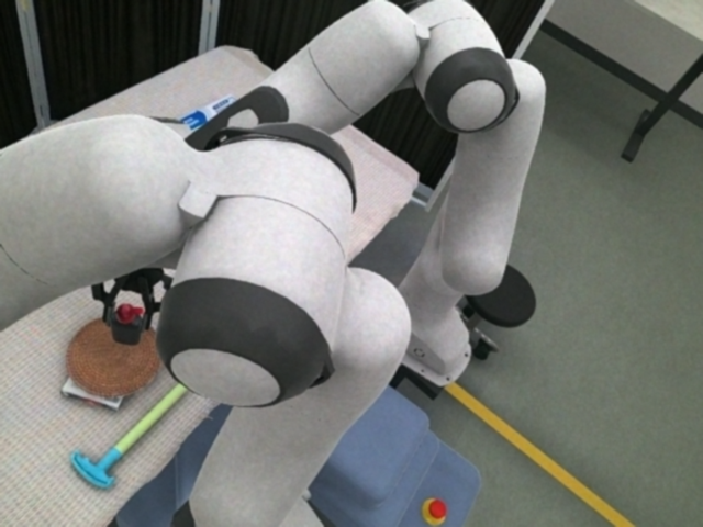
Operator: For this image, determine the depth of the white box near 75,390. Tell me briefly.
Robot: About 0.943m.
Operator: Could you figure out which of the black bottle near 125,333 and point 268,374 is farther away? Tell me briefly.
Robot: That would be the black bottle near 125,333.
Operator: Need depth of point 513,202 from the camera. Tell me briefly.
Robot: Estimated at 0.852m.
Operator: Of point 490,65 and point 109,332, which sits deeper in the scene? Tell me briefly.
Robot: Point 109,332 is the more distant one.
Operator: How far away from the viewer does point 288,270 sit? Tell me briefly.
Robot: Approximately 0.337m.
Operator: Which one is closer to the lens, the long blue green toy near 175,394 or point 346,348, in this image? Tell me briefly.
Robot: Point 346,348 is closest.
Operator: Quick one: depth of point 445,170? Tell me briefly.
Robot: Maybe 2.372m.
